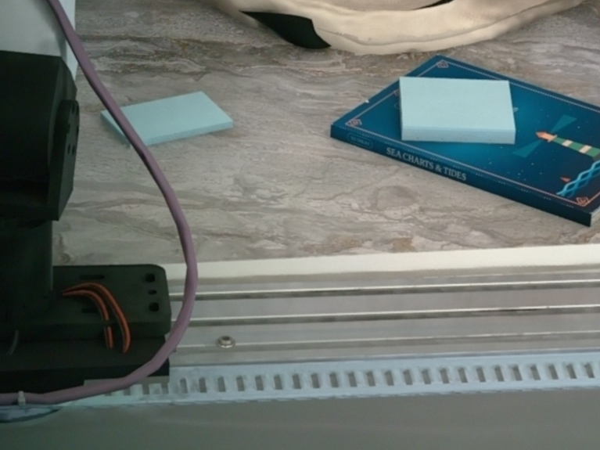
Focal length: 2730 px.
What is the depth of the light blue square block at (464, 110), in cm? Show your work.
Real size ~ 7.8 cm
Opposite edges: (399, 108), (513, 112)
Size in the image = sqrt((513 - 399)**2 + (112 - 108)**2) = 114 px
Depth = focal length * real size / size in the image = 2730 * 7.8 / 114 = 186.8 cm
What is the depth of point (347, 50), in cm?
199.1
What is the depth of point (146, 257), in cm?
171.3
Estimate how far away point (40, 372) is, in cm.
157.4
